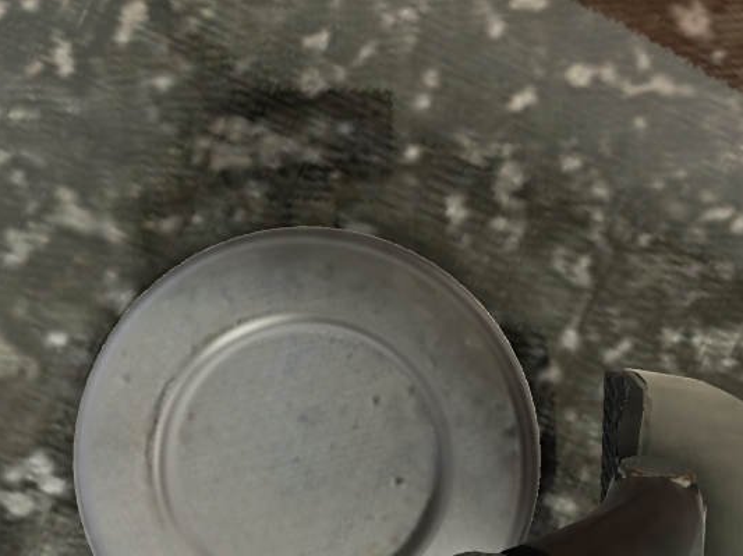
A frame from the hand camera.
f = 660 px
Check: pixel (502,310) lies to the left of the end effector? nope
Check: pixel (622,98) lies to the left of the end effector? nope
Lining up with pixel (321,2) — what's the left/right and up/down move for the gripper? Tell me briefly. You'd go 0.1 centimeters right and 9.9 centimeters up.
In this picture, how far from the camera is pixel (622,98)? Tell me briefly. The depth is 14.5 centimeters.
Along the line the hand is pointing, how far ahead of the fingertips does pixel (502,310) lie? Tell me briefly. About 1.4 centimeters.
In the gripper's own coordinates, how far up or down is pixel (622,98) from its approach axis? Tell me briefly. Move 7.8 centimeters up.
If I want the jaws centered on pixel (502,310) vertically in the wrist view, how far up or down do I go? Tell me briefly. Target offset 3.2 centimeters up.
